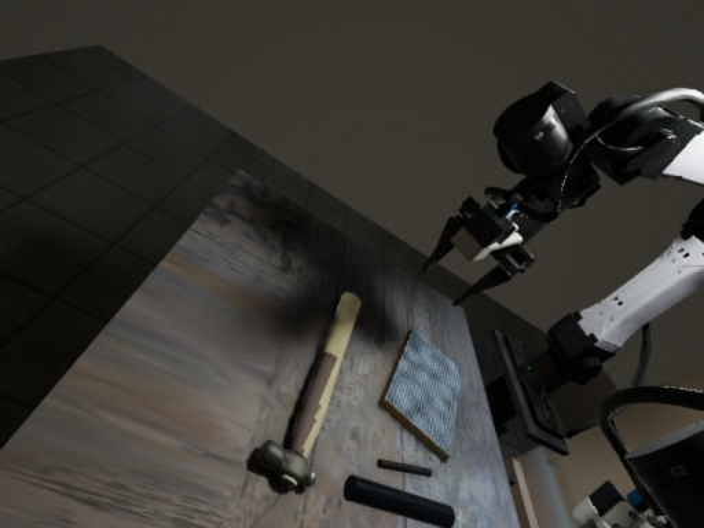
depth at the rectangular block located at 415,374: 49.9 cm.
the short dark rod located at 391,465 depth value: 38.5 cm.
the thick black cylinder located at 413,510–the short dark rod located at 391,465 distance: 4.5 cm.
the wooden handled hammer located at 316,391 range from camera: 37.9 cm.
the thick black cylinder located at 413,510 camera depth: 35.2 cm.
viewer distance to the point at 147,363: 32.0 cm.
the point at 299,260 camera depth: 54.4 cm.
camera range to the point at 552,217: 31.6 cm.
